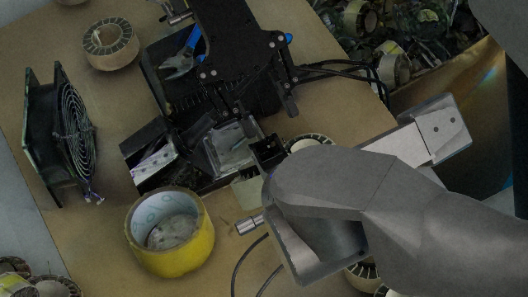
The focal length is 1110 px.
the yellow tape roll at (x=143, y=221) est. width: 9 centimeters.
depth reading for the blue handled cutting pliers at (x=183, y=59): 125 centimeters.
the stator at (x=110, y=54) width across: 7 centimeters.
